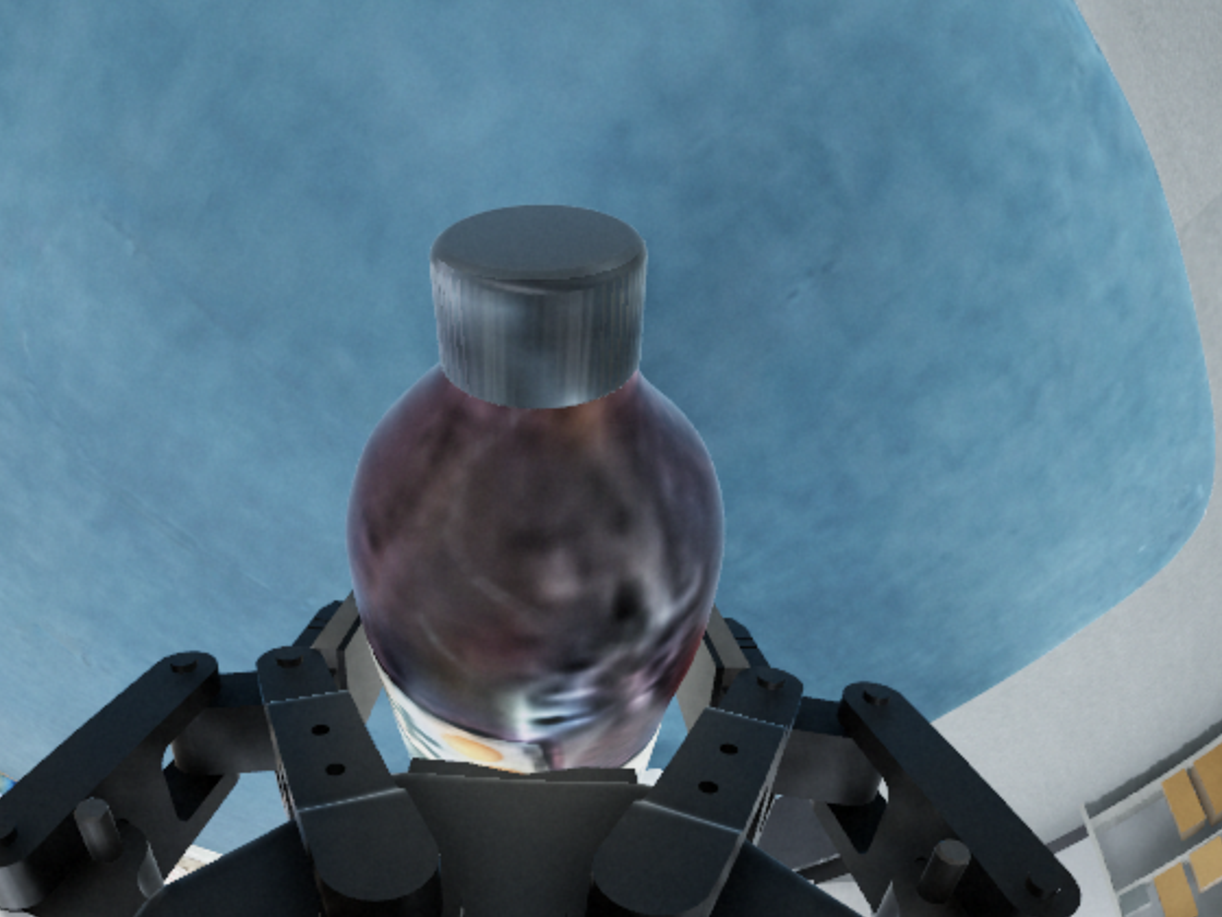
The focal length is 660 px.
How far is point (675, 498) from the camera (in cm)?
9.3
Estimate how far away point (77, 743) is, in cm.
7.5
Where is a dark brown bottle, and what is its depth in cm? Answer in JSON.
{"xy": [509, 588], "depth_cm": 8.6}
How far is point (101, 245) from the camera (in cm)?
18.1
